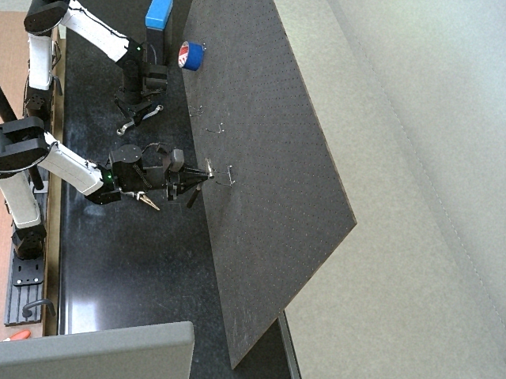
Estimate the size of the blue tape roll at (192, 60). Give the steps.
True size ≈ 8.1 cm
Edges: (187, 69), (193, 43)
Apparent size = sqrt((193 - 187)^2 + (69 - 43)^2) = 27 px
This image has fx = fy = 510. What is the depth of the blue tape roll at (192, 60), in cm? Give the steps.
Distance = focal length * true size / apparent size = 510 * 8.1 / 27 = 153.0 cm
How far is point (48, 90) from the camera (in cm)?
149.2
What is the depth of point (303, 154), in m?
0.955
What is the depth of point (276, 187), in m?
1.057
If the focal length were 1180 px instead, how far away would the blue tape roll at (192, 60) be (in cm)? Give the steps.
Distance = focal length * true size / apparent size = 1180 * 8.1 / 27 = 354.0 cm
